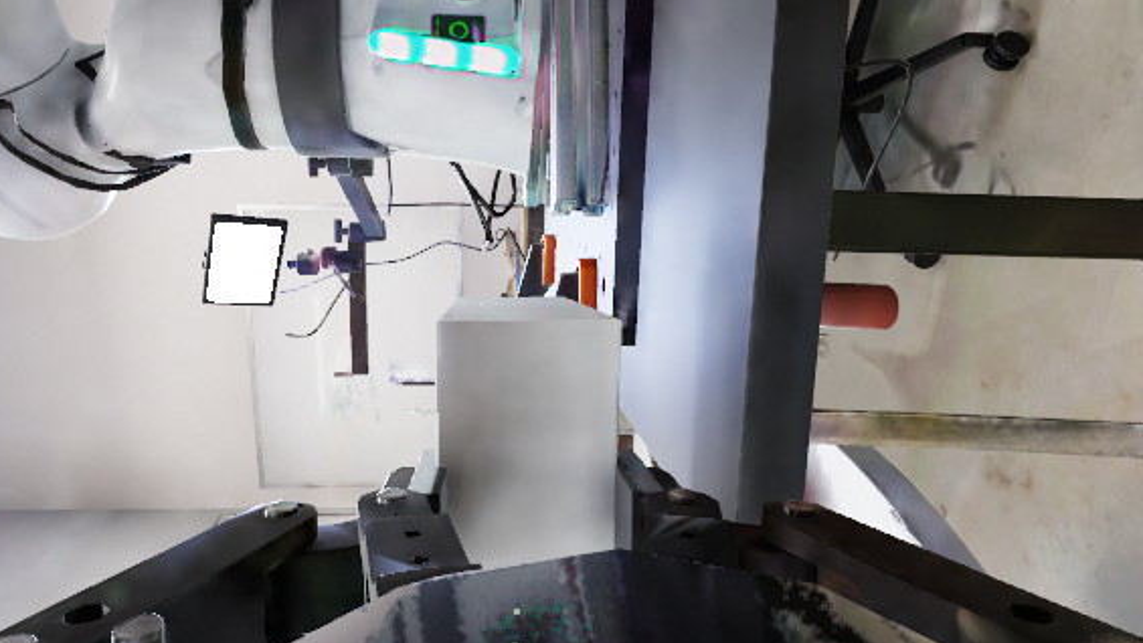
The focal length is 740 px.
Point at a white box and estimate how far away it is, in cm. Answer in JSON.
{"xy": [524, 342], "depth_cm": 15.4}
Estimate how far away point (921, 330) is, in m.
1.606
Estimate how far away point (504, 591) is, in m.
0.041
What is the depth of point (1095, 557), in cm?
115.8
